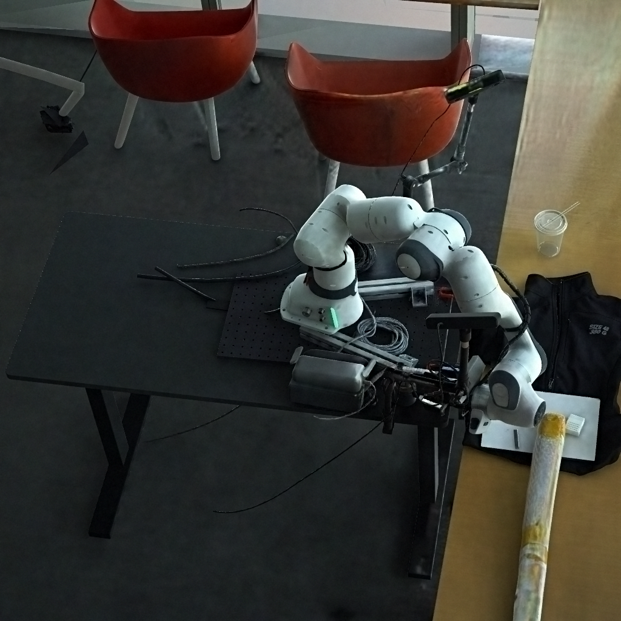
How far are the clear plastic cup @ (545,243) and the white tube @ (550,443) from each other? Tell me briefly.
Around 2.3 ft, point to point.
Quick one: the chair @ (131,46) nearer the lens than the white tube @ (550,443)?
no
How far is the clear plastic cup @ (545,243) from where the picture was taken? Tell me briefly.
14.9 ft from the camera.
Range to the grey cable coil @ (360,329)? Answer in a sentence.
That's 14.0 ft.
